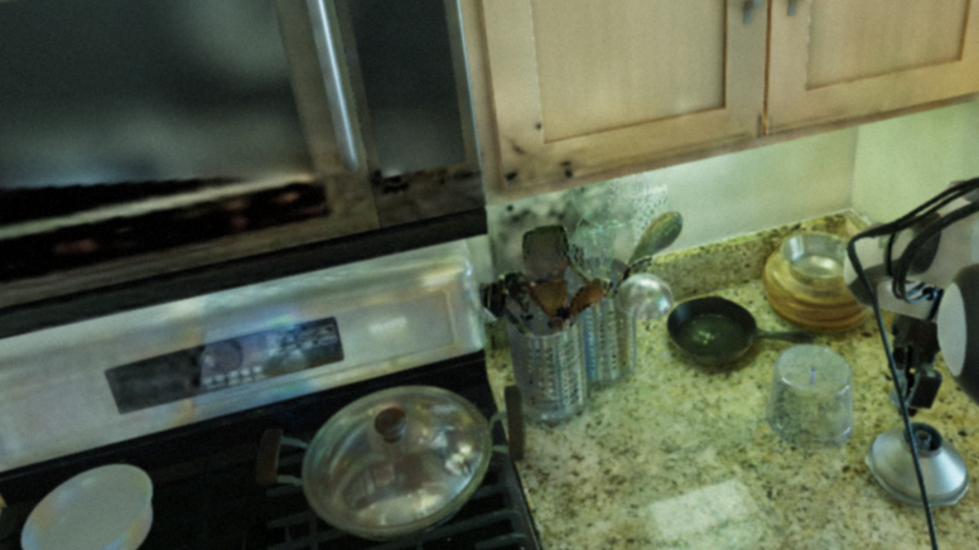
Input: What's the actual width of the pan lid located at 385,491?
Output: approximately 26.9 centimeters
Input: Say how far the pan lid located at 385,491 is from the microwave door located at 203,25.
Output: approximately 68.4 centimeters
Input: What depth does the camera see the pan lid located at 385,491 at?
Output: approximately 119.3 centimeters
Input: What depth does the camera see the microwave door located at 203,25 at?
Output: approximately 84.8 centimeters
